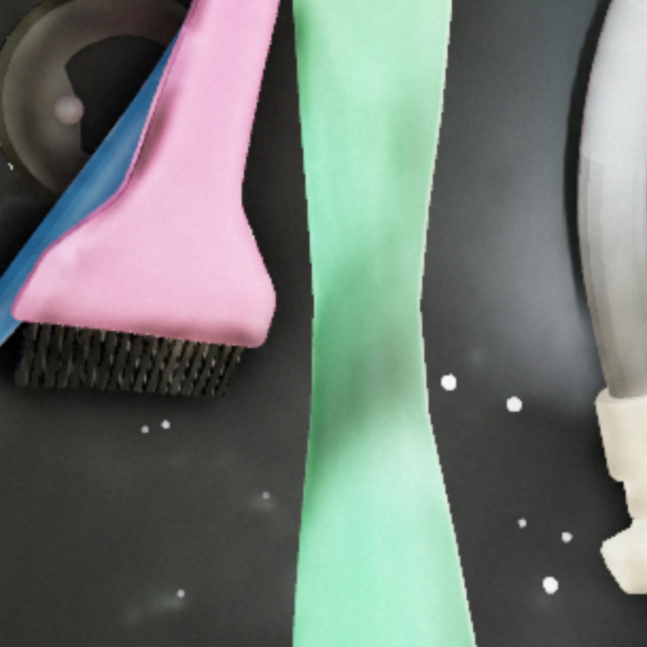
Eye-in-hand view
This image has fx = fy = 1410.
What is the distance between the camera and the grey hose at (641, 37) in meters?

About 0.298 m.

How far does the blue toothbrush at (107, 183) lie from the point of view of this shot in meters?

Maybe 0.319 m.

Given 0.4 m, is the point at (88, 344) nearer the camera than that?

yep

